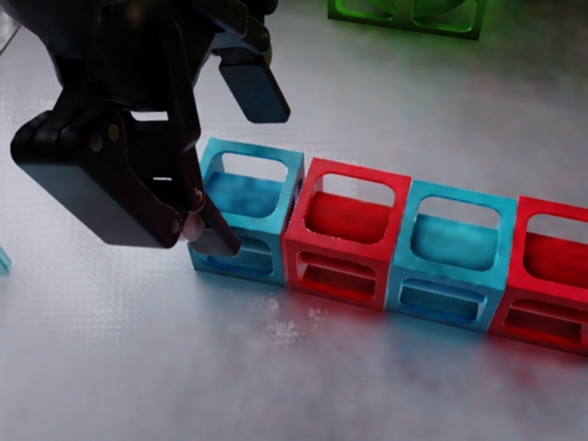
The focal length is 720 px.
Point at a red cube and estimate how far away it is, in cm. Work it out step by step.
Position in the image: (371, 236)
Endpoints: (328, 299), (357, 165)
Span in the image = √((357 − 328)² + (299 − 165)²) = 137 px
Physical span ≈ 6.2 cm
Distance from the camera = focal length × physical span ÷ span in the image = 720 × 6.2 ÷ 137 = 32.6 cm
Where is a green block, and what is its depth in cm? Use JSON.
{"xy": [428, 8], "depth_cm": 41.3}
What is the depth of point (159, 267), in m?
0.34
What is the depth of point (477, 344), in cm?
31.7
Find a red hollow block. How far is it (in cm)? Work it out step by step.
Position in the image: (552, 276)
Endpoints: (536, 346), (569, 205)
Span in the image = √((569 − 536)² + (346 − 205)²) = 145 px
Physical span ≈ 6.3 cm
Distance from the camera = focal length × physical span ÷ span in the image = 720 × 6.3 ÷ 145 = 31.3 cm
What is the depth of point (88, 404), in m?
0.31
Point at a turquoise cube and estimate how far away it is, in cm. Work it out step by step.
Position in the image: (433, 260)
Endpoints: (439, 324), (465, 189)
Span in the image = √((465 − 439)² + (324 − 189)²) = 137 px
Physical span ≈ 6.1 cm
Distance from the camera = focal length × physical span ÷ span in the image = 720 × 6.1 ÷ 137 = 32.1 cm
